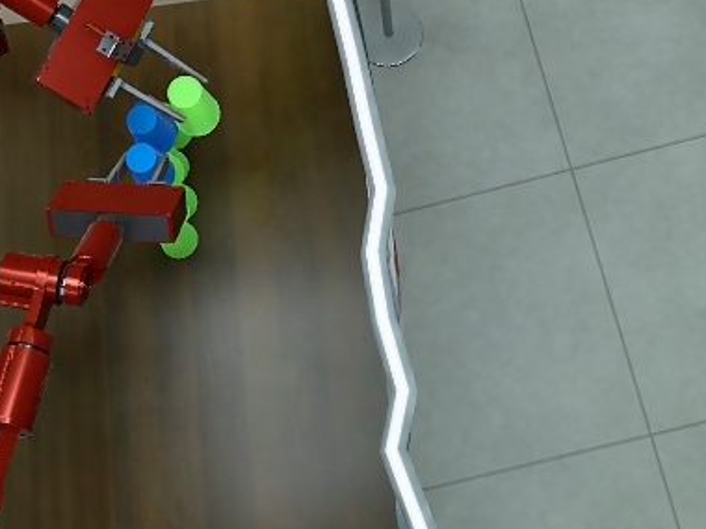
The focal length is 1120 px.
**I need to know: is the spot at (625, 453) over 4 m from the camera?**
no

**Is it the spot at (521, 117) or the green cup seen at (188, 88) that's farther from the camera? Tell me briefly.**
The spot at (521, 117) is further away.

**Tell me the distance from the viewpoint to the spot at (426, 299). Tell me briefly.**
I'd say 2.47 m.

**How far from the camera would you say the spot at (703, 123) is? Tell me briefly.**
2.50 m from the camera.

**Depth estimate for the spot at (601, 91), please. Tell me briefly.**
Maybe 2.53 m.

